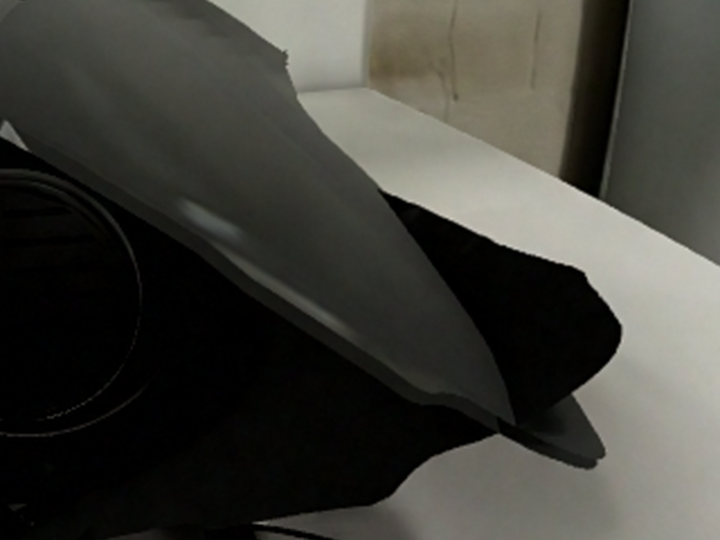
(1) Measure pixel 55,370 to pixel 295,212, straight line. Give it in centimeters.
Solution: 5.2 centimetres
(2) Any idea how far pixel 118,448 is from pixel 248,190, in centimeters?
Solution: 7.5 centimetres
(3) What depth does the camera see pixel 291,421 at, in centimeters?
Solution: 16.6 centimetres
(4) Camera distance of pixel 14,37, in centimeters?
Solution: 14.3 centimetres
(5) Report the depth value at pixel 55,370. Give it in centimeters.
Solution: 14.4 centimetres
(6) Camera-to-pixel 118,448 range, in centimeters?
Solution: 18.4 centimetres
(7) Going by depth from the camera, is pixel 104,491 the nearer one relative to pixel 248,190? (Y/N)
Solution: N
